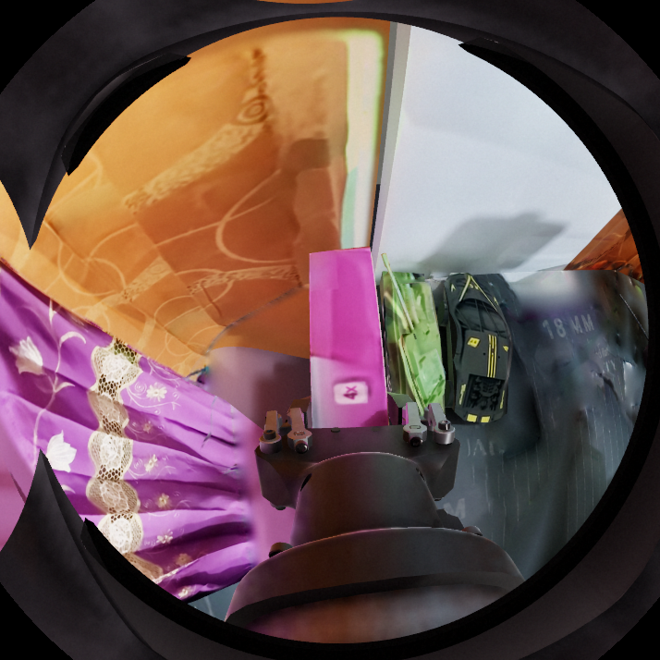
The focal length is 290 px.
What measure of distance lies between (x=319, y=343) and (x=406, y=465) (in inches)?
5.33

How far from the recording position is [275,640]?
0.027 ft

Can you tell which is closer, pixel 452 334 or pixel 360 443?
pixel 360 443

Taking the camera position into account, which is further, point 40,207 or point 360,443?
point 360,443

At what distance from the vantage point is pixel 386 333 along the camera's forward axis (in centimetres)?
31.7

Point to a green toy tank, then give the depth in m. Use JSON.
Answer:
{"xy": [402, 318], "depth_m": 0.308}

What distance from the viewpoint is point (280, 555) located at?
4.1 centimetres

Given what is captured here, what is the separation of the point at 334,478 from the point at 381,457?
0.059 ft

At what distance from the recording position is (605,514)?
0.007m

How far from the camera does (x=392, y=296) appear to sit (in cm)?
33.0

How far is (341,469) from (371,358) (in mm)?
124

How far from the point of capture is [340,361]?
0.204 meters

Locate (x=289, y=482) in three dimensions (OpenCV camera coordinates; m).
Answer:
(-0.016, 0.059, 0.099)

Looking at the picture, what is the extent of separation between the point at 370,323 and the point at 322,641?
0.643ft

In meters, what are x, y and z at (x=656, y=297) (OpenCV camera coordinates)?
(0.017, -0.002, 0.008)

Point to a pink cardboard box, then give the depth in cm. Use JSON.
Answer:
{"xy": [341, 301], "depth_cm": 22.0}

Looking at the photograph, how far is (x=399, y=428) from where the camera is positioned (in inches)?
5.30

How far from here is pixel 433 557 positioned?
0.106ft

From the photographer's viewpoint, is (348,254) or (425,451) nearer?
(425,451)
